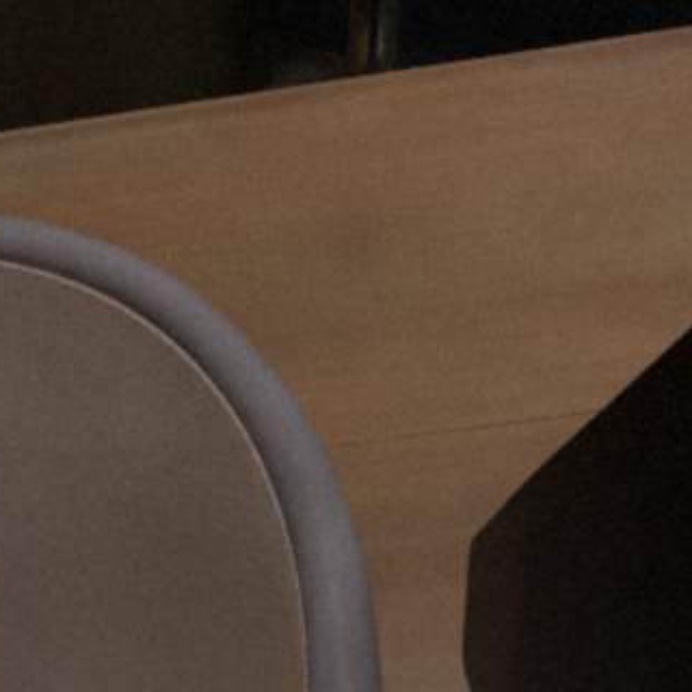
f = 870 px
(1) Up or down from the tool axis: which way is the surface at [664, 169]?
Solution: Up
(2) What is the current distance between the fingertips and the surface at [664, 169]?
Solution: 9.1 inches
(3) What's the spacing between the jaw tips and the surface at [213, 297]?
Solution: 7.0 inches
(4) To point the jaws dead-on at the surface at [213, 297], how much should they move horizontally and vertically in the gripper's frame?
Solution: 0.6 inches to the left, 0.8 inches down
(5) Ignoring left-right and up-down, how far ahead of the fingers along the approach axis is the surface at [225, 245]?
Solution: 7.6 inches
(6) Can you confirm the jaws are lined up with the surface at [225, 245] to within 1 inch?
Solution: Yes
